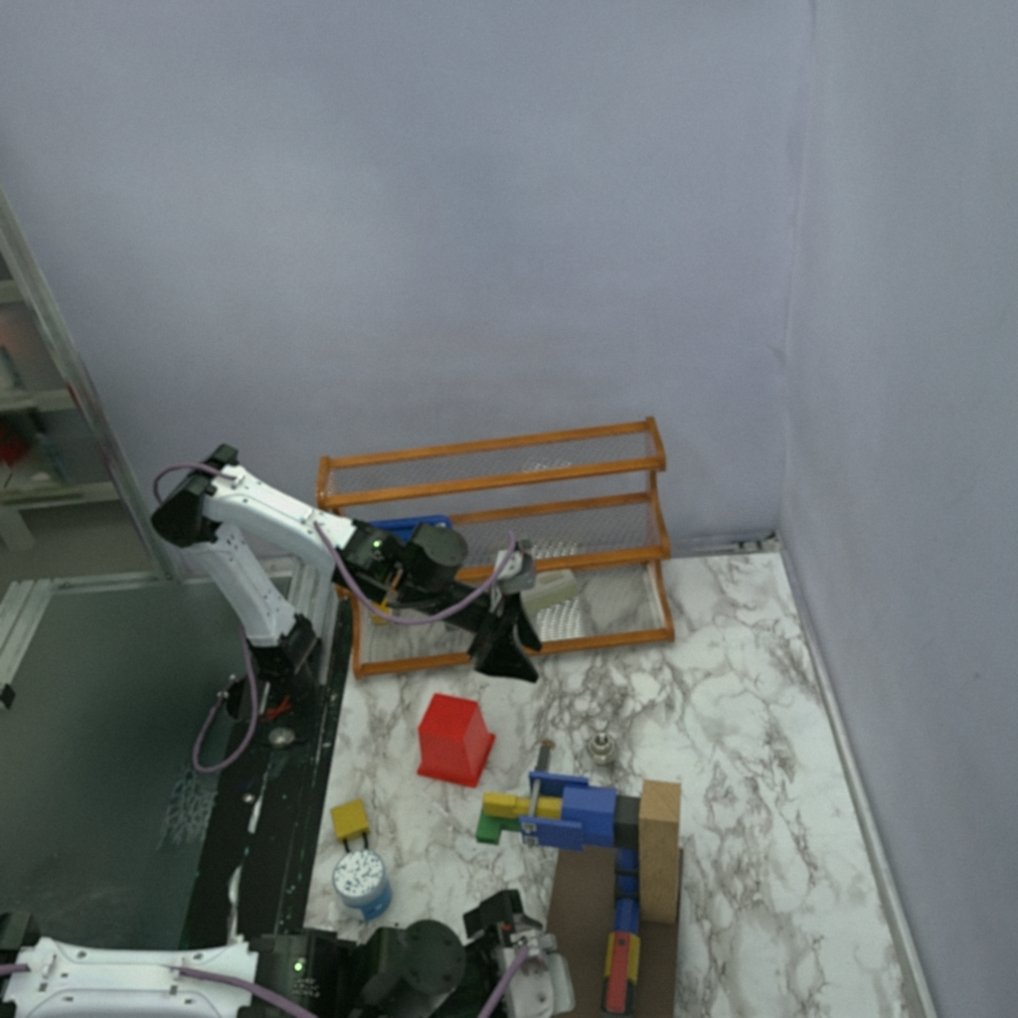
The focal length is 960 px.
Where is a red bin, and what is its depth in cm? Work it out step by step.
Location: (463, 756)
Edge pixels: (445, 782), (465, 697)
Apparent size = √((465 - 445)² + (782 - 697)²) = 87 px
Real size ≈ 12.2 cm
Distance = focal length × real size / apparent size = 960 × 12.2 / 87 = 134.6 cm
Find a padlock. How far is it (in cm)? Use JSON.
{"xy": [351, 815], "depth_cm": 127.4}
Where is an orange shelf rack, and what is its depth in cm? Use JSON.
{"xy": [612, 524], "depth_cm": 145.2}
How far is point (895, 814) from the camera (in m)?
1.133
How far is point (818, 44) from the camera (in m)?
1.095
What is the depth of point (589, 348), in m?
1.385
